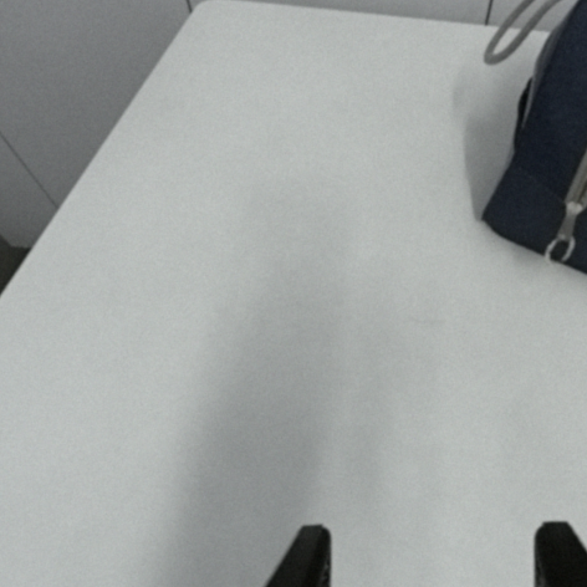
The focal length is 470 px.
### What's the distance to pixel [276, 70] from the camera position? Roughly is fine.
52 cm

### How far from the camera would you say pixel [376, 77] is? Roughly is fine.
50 cm

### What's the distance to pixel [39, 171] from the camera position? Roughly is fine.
110 cm

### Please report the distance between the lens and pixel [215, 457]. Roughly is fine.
34 cm

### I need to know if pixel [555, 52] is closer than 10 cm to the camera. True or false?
false

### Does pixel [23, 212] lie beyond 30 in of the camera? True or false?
true

